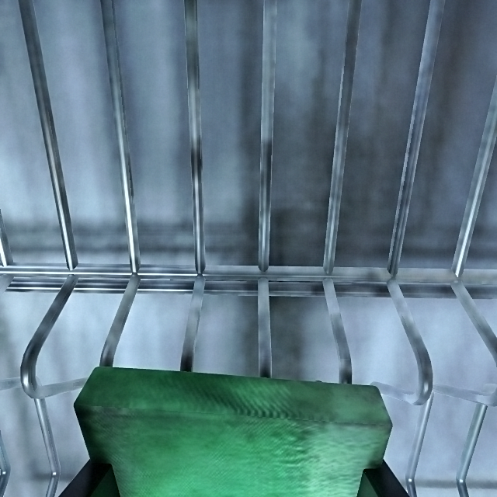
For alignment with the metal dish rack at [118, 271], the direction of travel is left.
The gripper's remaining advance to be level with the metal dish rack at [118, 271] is 0.016 m.
